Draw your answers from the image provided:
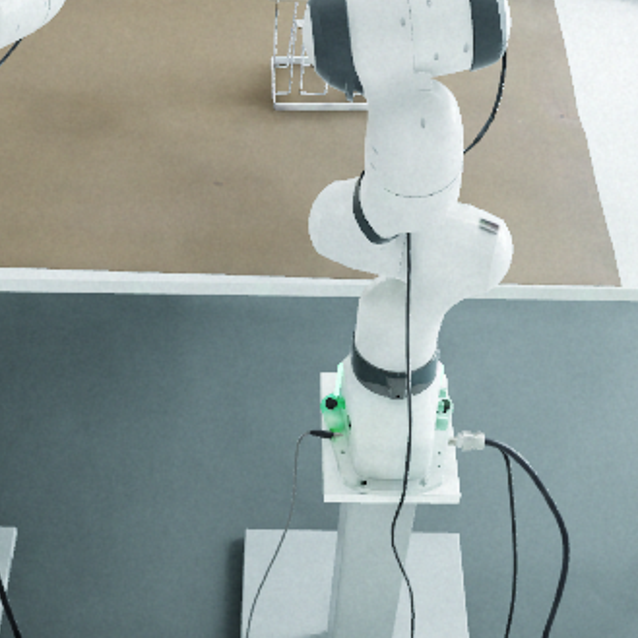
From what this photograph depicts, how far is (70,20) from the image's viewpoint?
2.307 metres

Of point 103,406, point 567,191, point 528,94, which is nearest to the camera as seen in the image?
point 567,191

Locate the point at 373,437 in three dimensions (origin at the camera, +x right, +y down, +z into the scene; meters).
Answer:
(0.072, 0.157, 1.763)

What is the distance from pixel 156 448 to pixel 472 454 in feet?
2.052

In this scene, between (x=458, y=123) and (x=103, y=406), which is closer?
(x=458, y=123)

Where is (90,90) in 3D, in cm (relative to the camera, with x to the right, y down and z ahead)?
(-37.6, -37.7, 217.6)

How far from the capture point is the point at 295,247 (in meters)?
1.947

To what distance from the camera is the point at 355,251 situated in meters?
1.604

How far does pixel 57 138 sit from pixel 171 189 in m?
0.217

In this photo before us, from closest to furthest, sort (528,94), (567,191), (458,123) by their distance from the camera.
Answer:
(458,123)
(567,191)
(528,94)

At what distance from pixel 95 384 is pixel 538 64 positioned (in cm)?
110.3

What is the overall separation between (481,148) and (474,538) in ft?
2.589

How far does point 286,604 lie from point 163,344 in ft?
2.235

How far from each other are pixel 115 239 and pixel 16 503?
30.90 inches

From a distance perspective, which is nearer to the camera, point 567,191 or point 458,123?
point 458,123

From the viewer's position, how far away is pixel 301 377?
9.056ft

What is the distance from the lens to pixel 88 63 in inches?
87.65

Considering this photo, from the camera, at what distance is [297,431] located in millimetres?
2662

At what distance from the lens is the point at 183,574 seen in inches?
95.46

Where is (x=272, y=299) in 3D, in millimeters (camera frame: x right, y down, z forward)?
(-102, -43, 2909)

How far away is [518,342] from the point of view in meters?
2.859

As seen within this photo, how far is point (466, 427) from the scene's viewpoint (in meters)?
2.691
